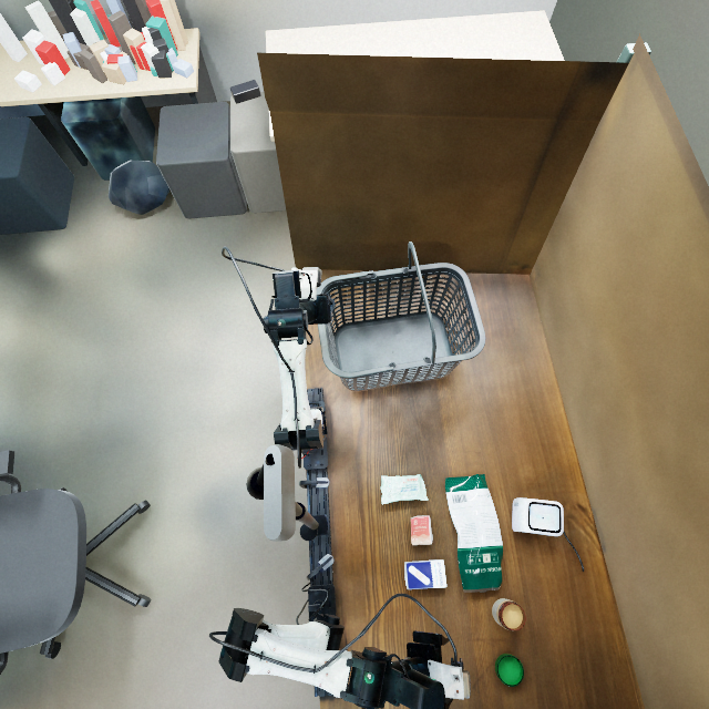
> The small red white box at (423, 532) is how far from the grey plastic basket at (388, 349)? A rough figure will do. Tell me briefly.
Around 2 feet, point to point.
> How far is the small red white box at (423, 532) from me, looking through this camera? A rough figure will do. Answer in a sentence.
That's 4 feet.
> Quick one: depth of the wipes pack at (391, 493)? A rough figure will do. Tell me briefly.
4 feet or so.
